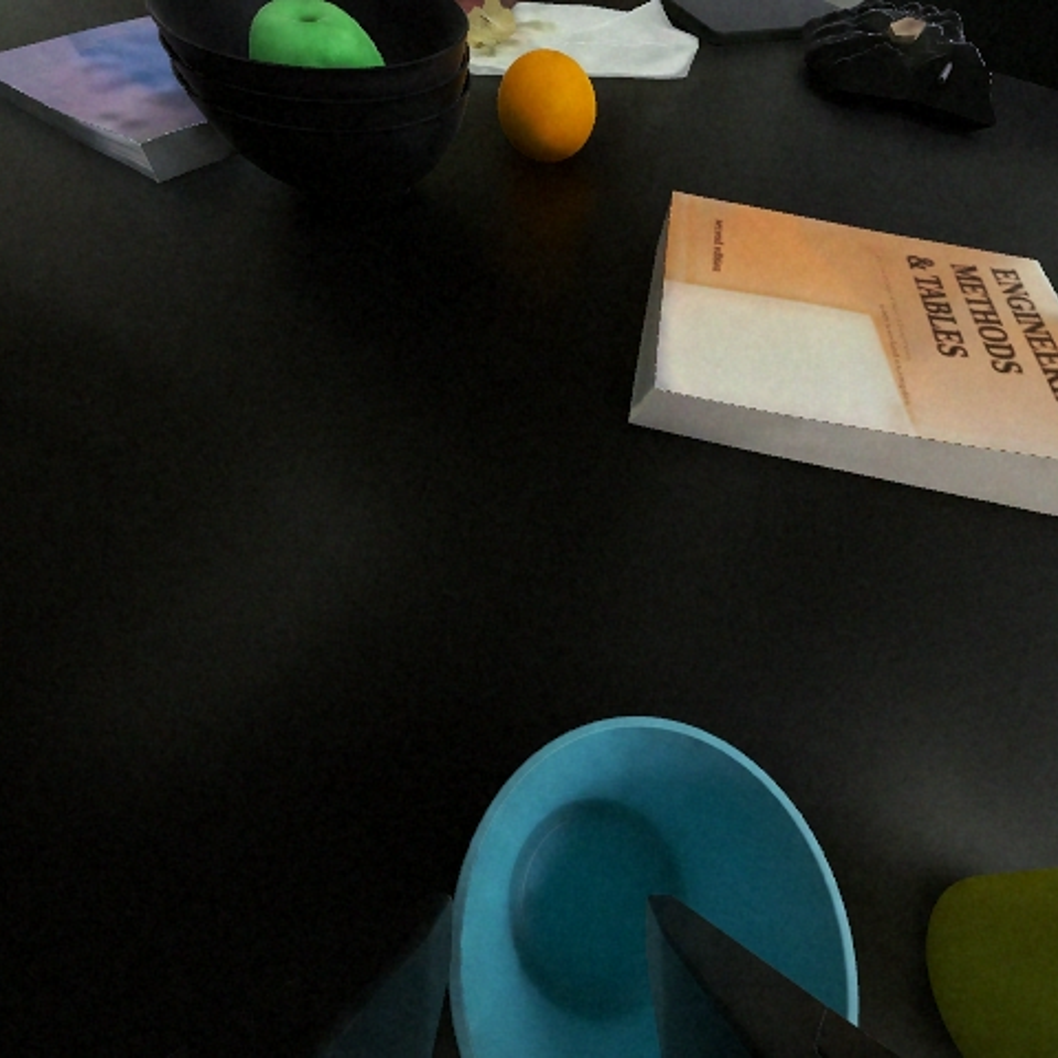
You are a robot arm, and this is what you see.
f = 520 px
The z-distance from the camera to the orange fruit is 15 inches.
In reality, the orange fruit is 3 inches wide.
